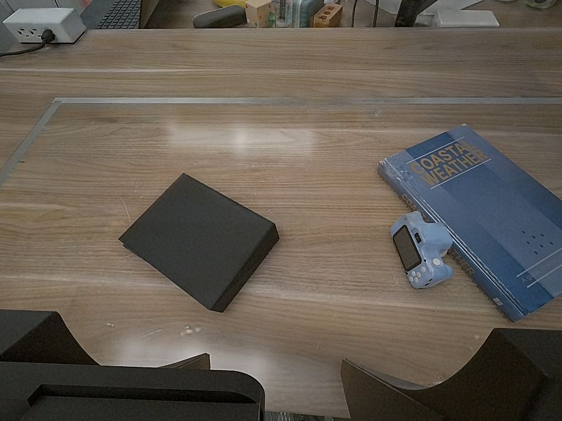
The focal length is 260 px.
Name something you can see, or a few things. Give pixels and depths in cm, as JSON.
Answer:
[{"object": "clear cup", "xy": [282, 10], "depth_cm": 70.8}, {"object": "white power strip box", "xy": [44, 23], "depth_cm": 58.3}, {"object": "wooden block", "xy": [331, 13], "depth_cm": 69.9}, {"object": "black rectangular block", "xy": [200, 238], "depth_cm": 32.5}]

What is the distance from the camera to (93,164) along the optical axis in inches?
16.88

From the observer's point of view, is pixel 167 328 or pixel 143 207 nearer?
pixel 167 328

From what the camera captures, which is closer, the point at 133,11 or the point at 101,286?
the point at 101,286

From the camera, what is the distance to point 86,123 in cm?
47.9

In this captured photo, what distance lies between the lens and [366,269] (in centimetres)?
32.6

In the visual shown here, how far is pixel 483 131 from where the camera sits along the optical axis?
0.44 m

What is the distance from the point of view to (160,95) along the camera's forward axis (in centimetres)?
51.3

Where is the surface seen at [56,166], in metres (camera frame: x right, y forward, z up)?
(-0.370, 0.429, 0.072)

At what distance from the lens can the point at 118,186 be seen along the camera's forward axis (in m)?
0.40

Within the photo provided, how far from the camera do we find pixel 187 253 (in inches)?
12.45

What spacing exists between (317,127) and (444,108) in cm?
23.4

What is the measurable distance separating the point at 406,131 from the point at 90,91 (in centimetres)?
61.5

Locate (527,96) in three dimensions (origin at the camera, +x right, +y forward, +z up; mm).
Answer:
(450, 475, 209)

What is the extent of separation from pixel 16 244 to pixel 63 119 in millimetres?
254

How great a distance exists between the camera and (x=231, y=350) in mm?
287

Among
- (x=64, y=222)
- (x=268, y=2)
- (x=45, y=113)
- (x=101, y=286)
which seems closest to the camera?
(x=101, y=286)

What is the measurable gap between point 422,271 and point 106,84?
662 mm
